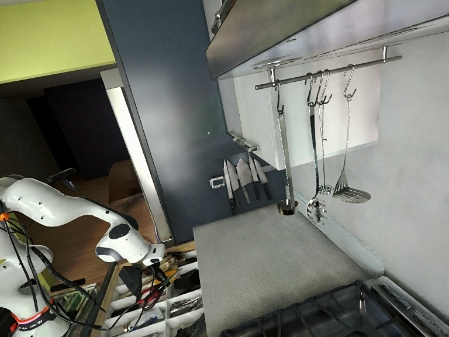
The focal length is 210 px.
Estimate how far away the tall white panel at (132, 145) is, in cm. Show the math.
Real size ≈ 87.2 cm
Endpoints: (113, 87), (164, 238)
Size in pixels = √((164 - 113)² + (238 - 87)²) = 159 px
Depth = focal length × real size / size in pixels = 210 × 87.2 / 159 = 115.2 cm
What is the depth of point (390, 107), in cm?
57.8
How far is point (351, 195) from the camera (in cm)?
58.5
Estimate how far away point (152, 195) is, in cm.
121.7
